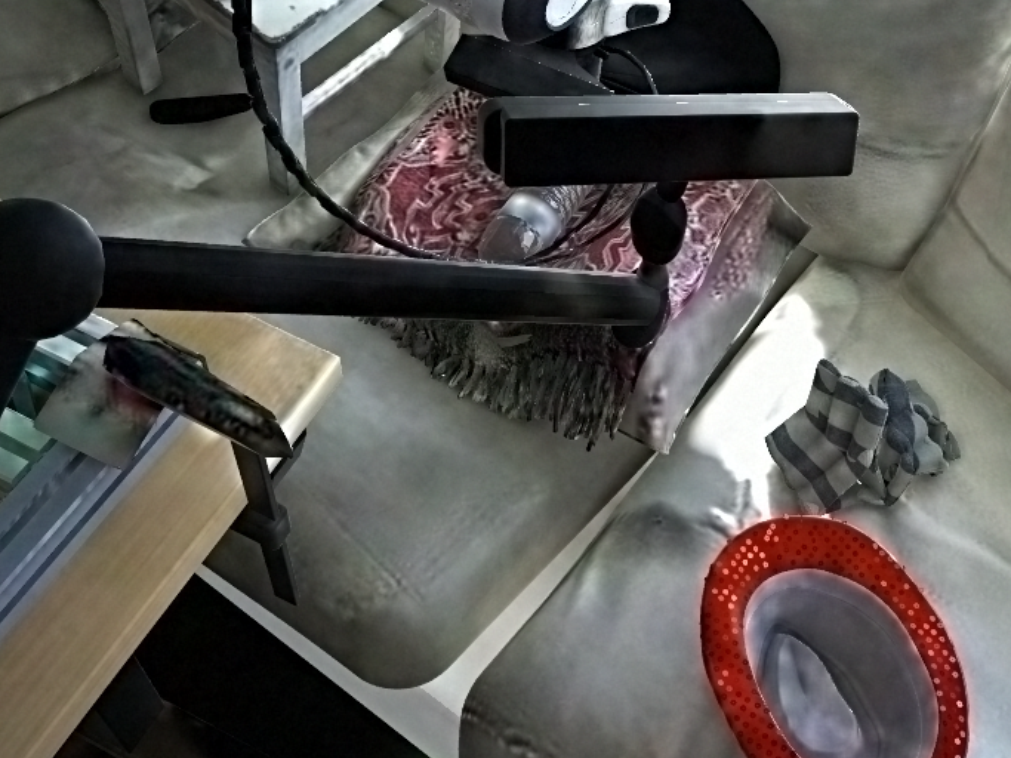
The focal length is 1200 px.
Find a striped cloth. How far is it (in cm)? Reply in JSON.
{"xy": [851, 425], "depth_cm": 114.2}
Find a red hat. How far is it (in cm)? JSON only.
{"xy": [834, 739], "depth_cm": 98.8}
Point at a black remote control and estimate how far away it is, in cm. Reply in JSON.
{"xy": [233, 102], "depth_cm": 140.3}
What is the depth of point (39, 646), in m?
0.66
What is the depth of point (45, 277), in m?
0.41
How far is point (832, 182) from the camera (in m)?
1.31
